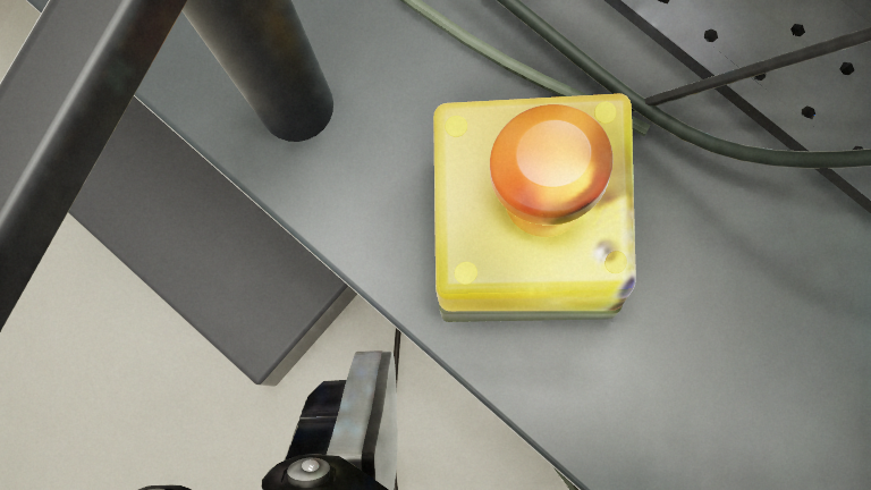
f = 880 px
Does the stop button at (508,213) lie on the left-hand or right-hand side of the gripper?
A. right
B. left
B
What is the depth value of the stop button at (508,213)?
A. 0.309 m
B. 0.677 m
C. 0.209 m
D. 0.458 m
A
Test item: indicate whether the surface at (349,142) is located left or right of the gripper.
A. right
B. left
B
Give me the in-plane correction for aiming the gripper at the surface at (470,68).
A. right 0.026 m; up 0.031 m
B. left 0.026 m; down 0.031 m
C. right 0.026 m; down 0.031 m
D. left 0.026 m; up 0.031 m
D
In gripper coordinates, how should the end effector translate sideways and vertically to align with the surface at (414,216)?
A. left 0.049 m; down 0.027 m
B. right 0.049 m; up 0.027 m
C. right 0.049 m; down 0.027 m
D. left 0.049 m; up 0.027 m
A
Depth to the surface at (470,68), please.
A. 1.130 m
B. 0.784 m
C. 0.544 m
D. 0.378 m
D
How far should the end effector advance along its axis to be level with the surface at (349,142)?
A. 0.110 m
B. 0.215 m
B
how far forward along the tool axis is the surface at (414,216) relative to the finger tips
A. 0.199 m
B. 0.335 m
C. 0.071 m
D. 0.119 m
A
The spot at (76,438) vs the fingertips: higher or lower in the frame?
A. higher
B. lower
B
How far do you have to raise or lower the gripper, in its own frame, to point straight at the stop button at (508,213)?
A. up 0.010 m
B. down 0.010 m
B
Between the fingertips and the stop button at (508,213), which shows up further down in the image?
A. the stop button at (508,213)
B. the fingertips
B
